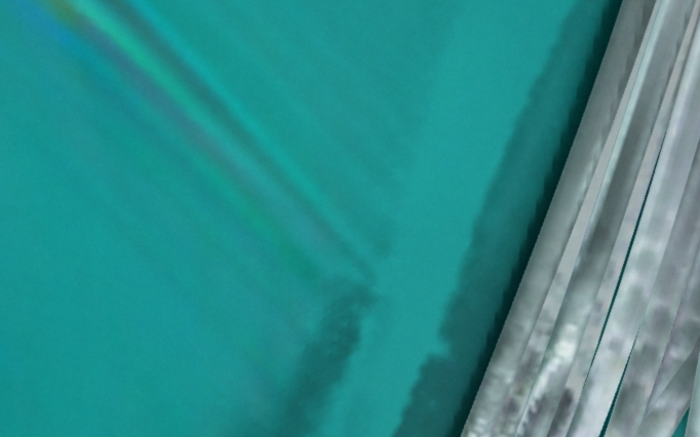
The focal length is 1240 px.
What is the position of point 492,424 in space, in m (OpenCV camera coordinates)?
(0.023, 0.033, 0.199)

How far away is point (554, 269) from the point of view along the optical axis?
0.630 ft

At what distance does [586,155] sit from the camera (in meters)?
0.186

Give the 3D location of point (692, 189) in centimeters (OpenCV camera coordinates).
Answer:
(5.0, -0.4, 18.6)

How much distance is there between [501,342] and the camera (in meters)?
0.196

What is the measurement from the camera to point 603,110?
7.23 inches

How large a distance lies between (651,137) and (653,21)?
0.055 feet

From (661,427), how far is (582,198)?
0.036 metres

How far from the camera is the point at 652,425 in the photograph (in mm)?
190

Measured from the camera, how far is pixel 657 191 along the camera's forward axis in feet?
0.583

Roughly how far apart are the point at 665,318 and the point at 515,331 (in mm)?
22

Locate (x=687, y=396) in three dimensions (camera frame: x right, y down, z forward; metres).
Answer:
(0.050, 0.027, 0.188)

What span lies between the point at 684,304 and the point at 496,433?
3.7cm

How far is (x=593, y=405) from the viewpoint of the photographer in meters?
0.187

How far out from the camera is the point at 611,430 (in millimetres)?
198

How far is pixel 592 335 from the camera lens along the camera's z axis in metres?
0.191
